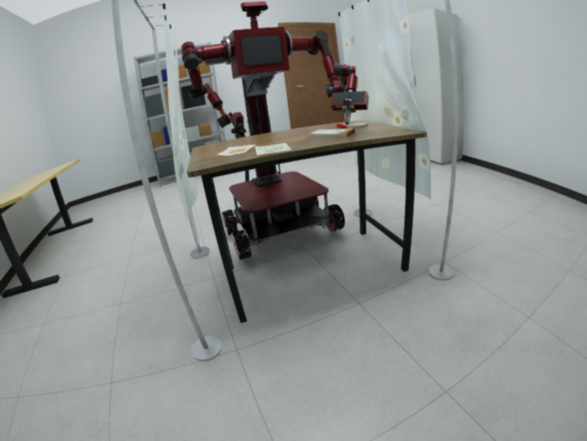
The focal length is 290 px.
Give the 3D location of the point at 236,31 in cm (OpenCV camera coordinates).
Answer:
(-31.2, -103.2, 136.2)

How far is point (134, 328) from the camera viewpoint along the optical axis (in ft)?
4.25

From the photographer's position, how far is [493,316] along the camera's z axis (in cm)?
107.5

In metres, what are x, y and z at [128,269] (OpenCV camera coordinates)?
(-1.165, 0.343, 1.836)

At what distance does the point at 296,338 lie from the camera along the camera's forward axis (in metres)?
1.18

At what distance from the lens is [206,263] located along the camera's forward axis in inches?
71.38

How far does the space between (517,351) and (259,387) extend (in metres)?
1.05

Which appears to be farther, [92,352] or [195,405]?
[92,352]

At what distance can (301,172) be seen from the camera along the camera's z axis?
3418 millimetres

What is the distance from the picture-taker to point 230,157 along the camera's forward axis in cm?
106.6

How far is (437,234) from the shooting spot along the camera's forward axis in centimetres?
179.2

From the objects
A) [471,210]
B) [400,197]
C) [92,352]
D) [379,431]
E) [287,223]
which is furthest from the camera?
[400,197]

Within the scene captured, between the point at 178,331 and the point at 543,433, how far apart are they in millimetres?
1577

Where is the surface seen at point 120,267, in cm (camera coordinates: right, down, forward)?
(-125.9, 34.2, 186.5)

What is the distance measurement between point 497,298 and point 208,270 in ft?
5.34

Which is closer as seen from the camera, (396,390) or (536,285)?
(396,390)

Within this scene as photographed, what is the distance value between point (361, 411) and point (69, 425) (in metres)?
1.16

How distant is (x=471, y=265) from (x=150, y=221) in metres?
2.66

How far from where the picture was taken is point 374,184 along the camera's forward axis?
2.77m

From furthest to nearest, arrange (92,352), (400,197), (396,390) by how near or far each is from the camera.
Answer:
(400,197)
(92,352)
(396,390)

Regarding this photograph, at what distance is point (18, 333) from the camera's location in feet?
3.91

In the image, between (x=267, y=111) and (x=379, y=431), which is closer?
(x=379, y=431)

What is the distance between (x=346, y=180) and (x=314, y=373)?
7.419 ft
